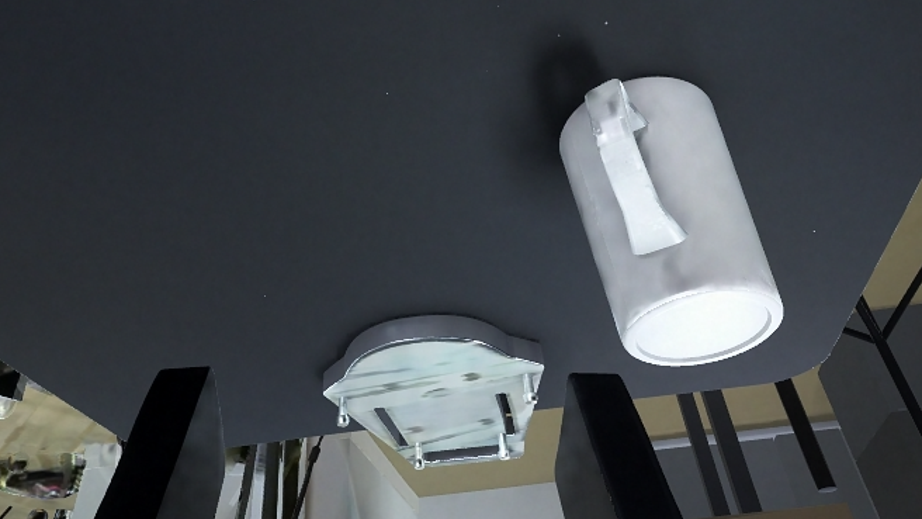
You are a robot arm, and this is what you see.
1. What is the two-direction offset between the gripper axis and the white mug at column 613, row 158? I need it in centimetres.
Go 9.8 centimetres right and 5.0 centimetres down.
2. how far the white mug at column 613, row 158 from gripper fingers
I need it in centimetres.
About 23.2 centimetres from the white mug at column 613, row 158.
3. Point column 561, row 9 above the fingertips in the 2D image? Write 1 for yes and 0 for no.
1.
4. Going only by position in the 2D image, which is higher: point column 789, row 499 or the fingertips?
The fingertips are higher in the 2D image.
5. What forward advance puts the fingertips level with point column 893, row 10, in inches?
Looks like 10.4 inches.
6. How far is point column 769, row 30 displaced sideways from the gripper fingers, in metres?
Best guess: 0.185 metres right.
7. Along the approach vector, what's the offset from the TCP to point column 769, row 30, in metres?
0.266 metres.
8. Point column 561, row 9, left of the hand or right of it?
For point column 561, row 9, it's right.
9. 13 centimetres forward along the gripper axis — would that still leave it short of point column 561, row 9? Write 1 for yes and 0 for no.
1
